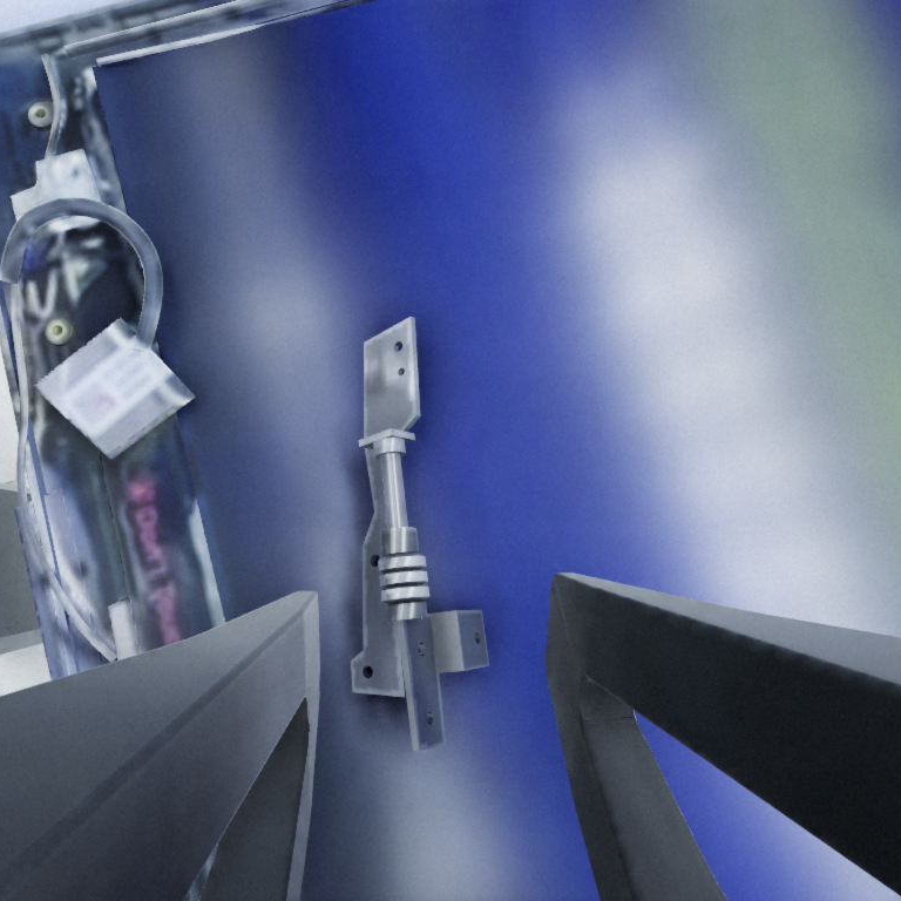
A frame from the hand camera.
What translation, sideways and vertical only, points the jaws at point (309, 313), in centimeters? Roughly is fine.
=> 2 cm left / 3 cm up
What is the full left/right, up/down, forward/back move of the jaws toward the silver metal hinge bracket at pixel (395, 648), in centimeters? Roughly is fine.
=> 0 cm left / 2 cm down / 3 cm forward
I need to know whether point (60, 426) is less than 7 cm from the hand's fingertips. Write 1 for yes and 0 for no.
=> 0
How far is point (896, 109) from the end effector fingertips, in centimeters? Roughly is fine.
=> 16 cm
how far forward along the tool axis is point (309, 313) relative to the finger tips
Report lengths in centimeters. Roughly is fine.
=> 7 cm
